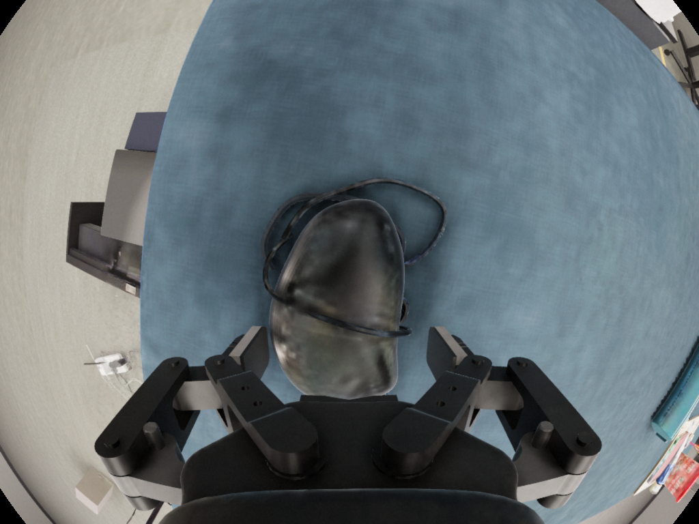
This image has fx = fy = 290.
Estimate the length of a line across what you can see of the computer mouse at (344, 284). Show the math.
Actual size ~ 8.2 cm
Opposite edges: (265, 260), (408, 304)
Size in the image = sqrt((408 - 265)**2 + (304 - 260)**2) = 150 px
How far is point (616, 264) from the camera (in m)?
0.163
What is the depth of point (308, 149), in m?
0.147
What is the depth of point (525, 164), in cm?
15.0
